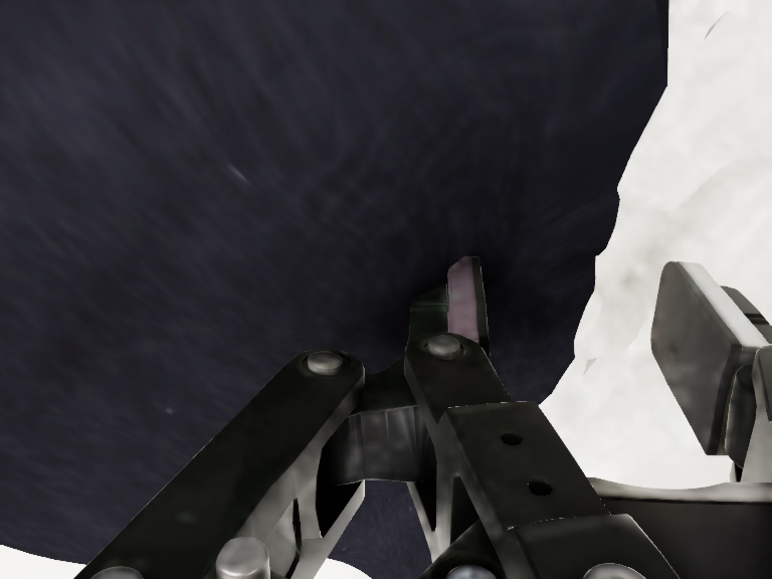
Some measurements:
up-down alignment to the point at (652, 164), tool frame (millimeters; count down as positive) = -19
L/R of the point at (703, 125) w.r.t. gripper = right
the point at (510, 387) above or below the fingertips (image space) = below
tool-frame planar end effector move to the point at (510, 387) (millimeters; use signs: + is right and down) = -9, 27
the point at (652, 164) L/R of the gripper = right
